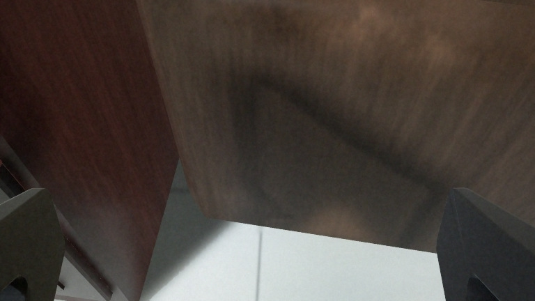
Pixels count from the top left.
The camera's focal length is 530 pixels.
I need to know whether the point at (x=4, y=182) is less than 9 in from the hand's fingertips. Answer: No
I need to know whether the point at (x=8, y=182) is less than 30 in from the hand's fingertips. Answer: Yes
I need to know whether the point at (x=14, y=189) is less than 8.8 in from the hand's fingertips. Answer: No
